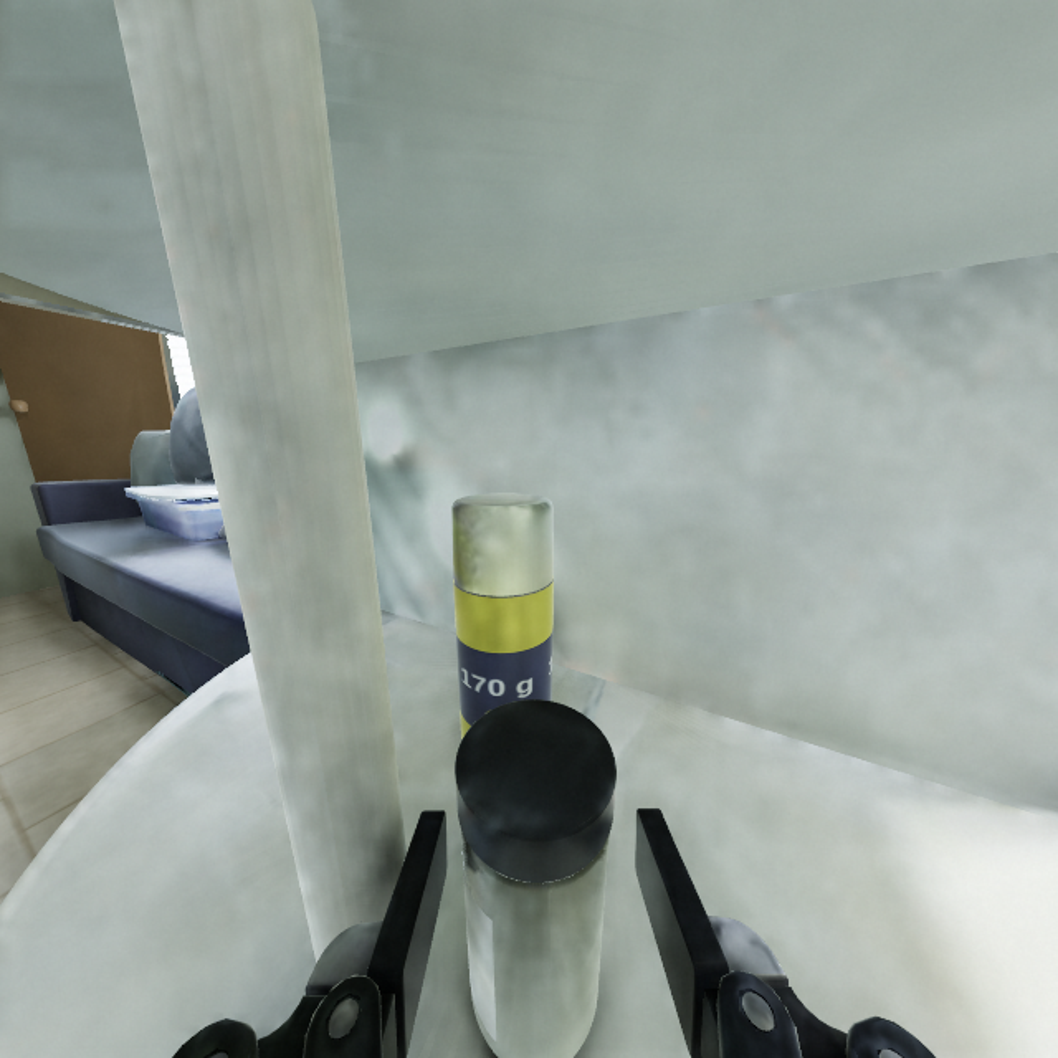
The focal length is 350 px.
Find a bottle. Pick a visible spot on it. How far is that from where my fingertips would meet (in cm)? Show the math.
Where the fingertips would meet: at (540, 820), depth ≈ 11.1 cm
Bottle: at (524, 976), depth ≈ 9.0 cm
Forward = object depth − fingertip depth = 9.0 − 11.1 = -2.1 cm
Right of the fingertips ≈ -0.5 cm
Down from the fingertips ≈ 2.2 cm
Total distance = √(forward² + right² + down²) = √((-2.1)² + (-0.5)² + 2.2²) = 3.1 cm
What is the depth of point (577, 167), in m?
0.096
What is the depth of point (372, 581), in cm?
8.4
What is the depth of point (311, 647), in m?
0.073
